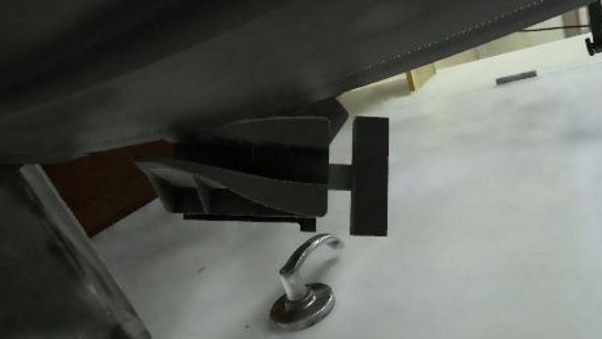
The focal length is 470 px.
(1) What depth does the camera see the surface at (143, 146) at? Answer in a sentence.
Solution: The surface at (143, 146) appears at a camera distance of 1560 millimeters.
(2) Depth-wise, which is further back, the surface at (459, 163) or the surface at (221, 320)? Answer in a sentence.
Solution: Of the surface at (459, 163) and the surface at (221, 320), the one sitting further away is the surface at (459, 163).
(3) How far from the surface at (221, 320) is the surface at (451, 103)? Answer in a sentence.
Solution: From the surface at (451, 103) to the surface at (221, 320) it is 1037 millimeters.
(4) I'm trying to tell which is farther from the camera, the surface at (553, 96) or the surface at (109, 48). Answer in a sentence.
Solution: Comparing the surface at (553, 96) with the surface at (109, 48), the object at greater depth is the surface at (553, 96).
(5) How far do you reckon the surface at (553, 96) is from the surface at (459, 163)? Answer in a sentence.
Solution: Between the surface at (553, 96) and the surface at (459, 163), the distance is 414 millimeters.
